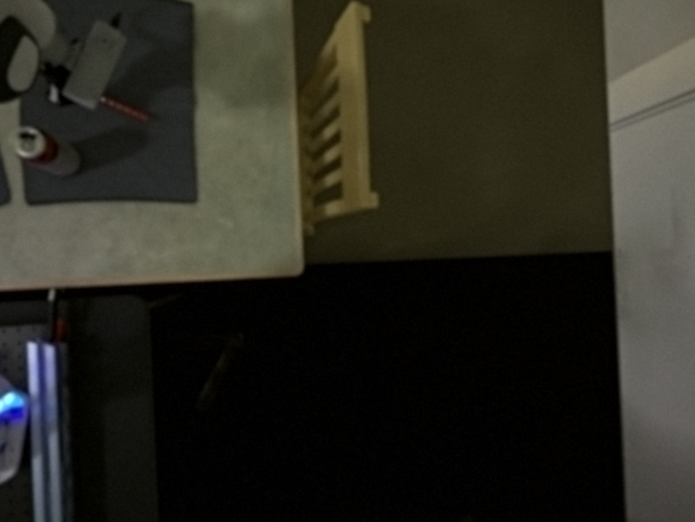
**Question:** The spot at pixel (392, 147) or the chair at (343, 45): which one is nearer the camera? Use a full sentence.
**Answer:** The spot at pixel (392, 147) and the chair at (343, 45) differ in depth, and the closer of them is the chair at (343, 45).

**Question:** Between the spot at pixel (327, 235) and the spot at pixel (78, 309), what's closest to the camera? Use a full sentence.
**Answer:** For the spot at pixel (327, 235) versus the spot at pixel (78, 309), closer to the camera is the spot at pixel (78, 309).

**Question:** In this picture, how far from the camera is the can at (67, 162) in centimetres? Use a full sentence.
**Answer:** The distance between the lens and the can at (67, 162) is 70.9 centimeters.

